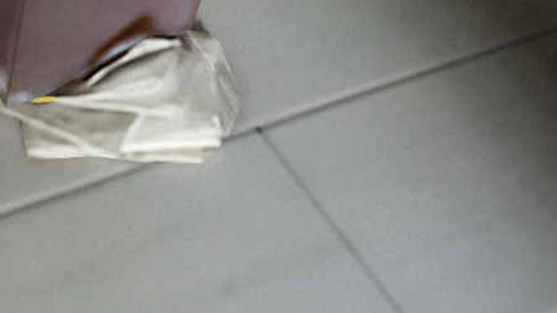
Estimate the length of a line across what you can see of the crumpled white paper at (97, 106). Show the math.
Real span ≈ 12.0 cm
Opposite edges: (10, 115), (238, 92)
Span in the image = sqrt((238 - 10)^2 + (115 - 92)^2) = 229 px
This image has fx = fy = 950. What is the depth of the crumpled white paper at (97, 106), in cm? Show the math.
Distance = focal length * real span / span in the image = 950 * 12.0 / 229 = 49.8 cm
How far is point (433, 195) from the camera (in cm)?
49.4
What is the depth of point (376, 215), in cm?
47.7
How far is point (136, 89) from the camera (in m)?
0.469
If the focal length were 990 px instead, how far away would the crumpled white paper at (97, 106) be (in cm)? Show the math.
Distance = focal length * real span / span in the image = 990 * 12.0 / 229 = 51.9 cm
